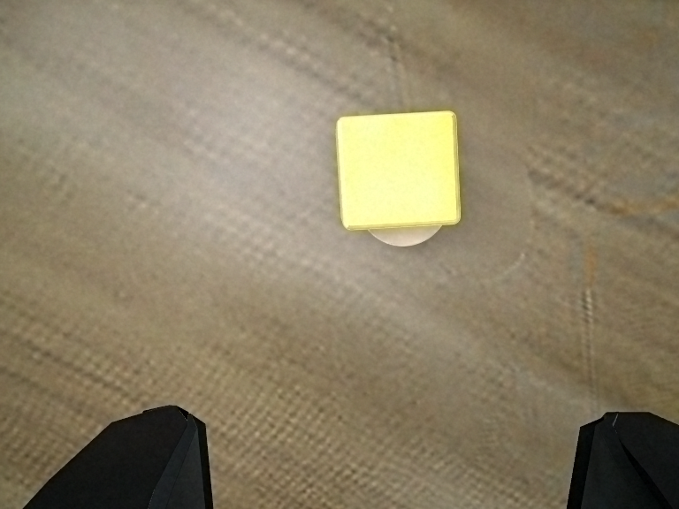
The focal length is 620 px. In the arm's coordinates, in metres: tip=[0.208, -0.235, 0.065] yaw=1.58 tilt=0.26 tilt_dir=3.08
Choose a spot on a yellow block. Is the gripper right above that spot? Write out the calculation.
Yellow block: pixel (412, 153)
Where the gripper would land: (352, 301)
Offset right in the image ≈ 0.012 m
Offset up in the image ≈ 0.050 m
Image right, in the arm's axes = (cos(yaw), sin(yaw)) = (cos(1.58), sin(1.58)) = (-0.009, 1.000)
Image up, in the arm's axes = (-sin(yaw), cos(yaw)) = (-1.000, -0.009)
Move = offset right * image right + offset up * image up = 0.012 * (-0.009, 1.000) + 0.050 * (-1.000, -0.009) = (-0.050, 0.012) m
New position = tip + move = (0.208, -0.235) + (-0.050, 0.012) = (0.158, -0.223) m
Length of the move = sqrt((-0.050)^2 + 0.012^2) = 0.051 m
Lined up (within 0.02 m)? 0.051 >= 0.02, so no
